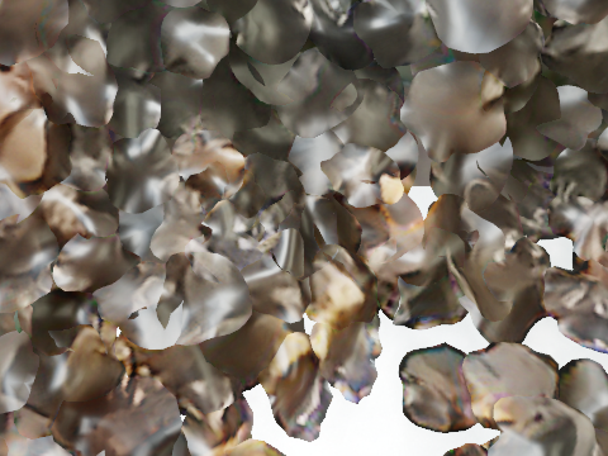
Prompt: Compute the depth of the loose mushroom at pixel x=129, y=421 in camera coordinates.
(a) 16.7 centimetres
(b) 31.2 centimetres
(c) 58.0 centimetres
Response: b

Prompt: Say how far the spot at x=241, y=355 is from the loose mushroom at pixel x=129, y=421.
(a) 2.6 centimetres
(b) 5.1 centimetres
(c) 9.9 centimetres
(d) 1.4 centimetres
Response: b

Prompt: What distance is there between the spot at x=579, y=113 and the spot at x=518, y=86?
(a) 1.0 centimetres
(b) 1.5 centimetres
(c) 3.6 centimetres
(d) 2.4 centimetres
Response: c

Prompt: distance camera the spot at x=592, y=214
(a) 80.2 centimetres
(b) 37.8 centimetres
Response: b

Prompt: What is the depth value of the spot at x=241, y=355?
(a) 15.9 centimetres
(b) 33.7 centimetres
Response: b

